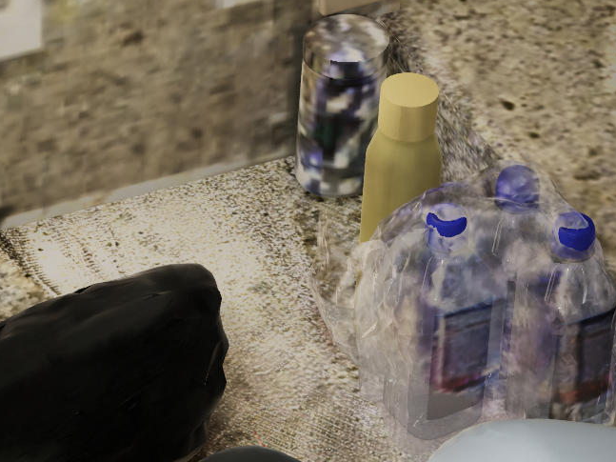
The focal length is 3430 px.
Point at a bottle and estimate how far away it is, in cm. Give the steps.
Pixel: (575, 237)
Endpoints: (564, 245), (593, 222)
Size in pixels = sqrt((593 - 564)^2 + (245 - 222)^2) = 37 px
Physical size ≈ 2.7 cm
Depth = focal length * physical size / size in pixels = 3430 * 2.7 / 37 = 250.3 cm
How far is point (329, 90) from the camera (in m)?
2.646
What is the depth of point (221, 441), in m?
2.463
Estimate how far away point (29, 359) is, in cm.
235.5
